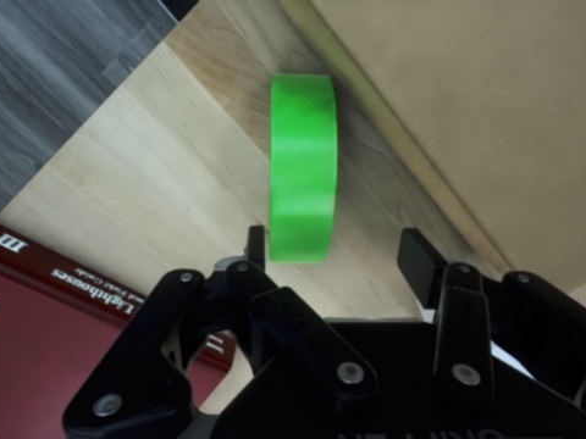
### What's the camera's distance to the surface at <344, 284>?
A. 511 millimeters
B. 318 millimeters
B

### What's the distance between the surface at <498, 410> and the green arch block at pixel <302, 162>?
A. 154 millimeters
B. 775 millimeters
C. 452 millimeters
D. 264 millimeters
A

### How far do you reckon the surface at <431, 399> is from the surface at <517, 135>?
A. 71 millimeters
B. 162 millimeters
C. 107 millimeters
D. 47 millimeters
B

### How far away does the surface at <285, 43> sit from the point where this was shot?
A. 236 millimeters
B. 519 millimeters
A

